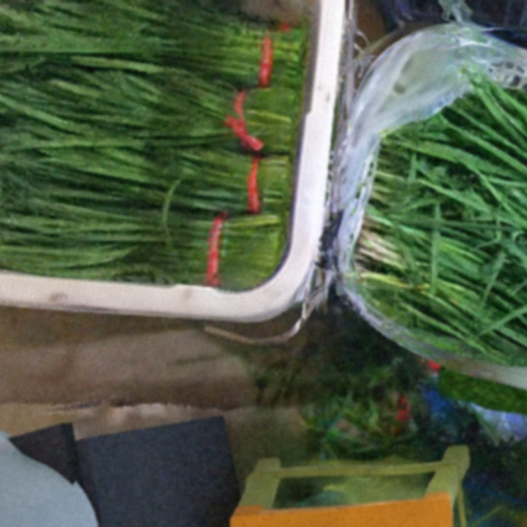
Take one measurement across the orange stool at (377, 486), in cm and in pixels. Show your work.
Real size ≈ 24.0 cm
Opposite edges: (246, 486), (460, 486)
Size in the image = 460 − 246 = 214 px
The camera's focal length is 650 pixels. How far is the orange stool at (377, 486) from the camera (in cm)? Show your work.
Distance = focal length × real size / size in the image = 650 × 24.0 / 214 = 72.9 cm
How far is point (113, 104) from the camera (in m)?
0.721
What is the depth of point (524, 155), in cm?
72.4
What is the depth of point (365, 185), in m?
0.710
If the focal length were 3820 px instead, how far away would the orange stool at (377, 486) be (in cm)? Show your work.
Distance = focal length × real size / size in the image = 3820 × 24.0 / 214 = 428.4 cm
